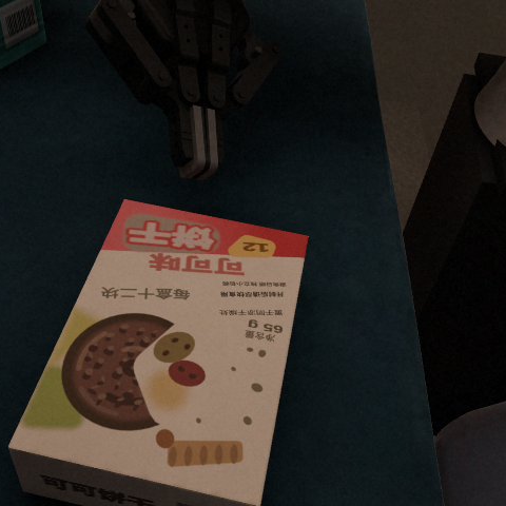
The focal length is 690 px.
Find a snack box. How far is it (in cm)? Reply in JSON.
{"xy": [143, 371], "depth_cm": 29.7}
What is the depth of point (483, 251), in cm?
52.6
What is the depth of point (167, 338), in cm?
30.9
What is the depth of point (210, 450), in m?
0.275
